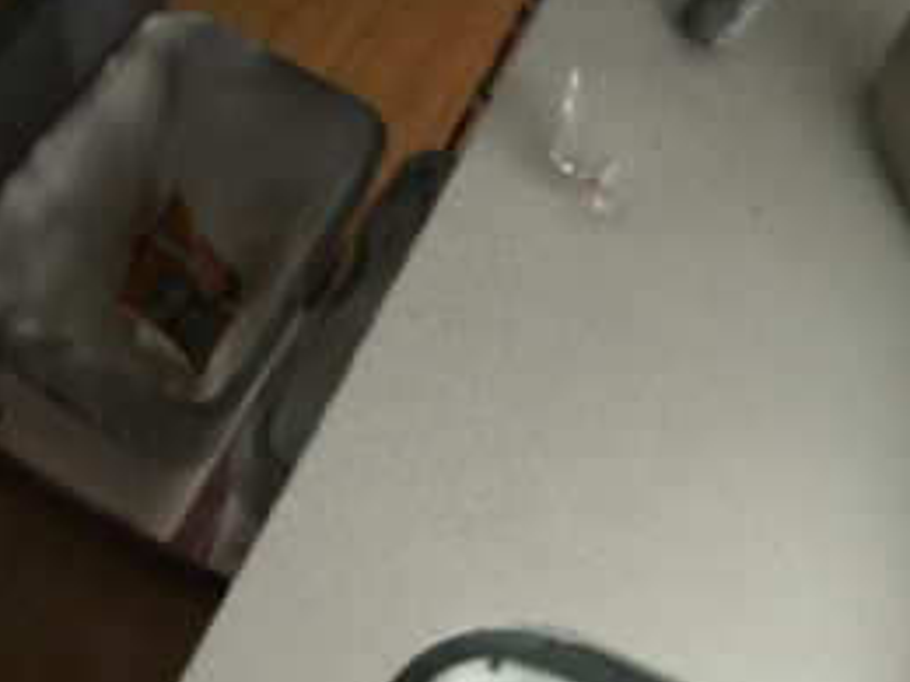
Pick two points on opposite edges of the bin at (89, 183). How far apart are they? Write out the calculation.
Physical size ≈ 27.5 cm
Opposite edges: (13, 175), (286, 335)
Size in the image = sqrt((286 - 13)^2 + (335 - 175)^2) = 316 px
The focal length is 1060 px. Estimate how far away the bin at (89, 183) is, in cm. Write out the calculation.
Depth = focal length * physical size / size in the image = 1060 * 27.5 / 316 = 92.2 cm
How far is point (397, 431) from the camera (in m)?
0.623
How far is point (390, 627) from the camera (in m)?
0.561
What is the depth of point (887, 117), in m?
0.855
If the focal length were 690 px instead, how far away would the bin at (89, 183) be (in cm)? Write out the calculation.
Depth = focal length * physical size / size in the image = 690 * 27.5 / 316 = 60.0 cm
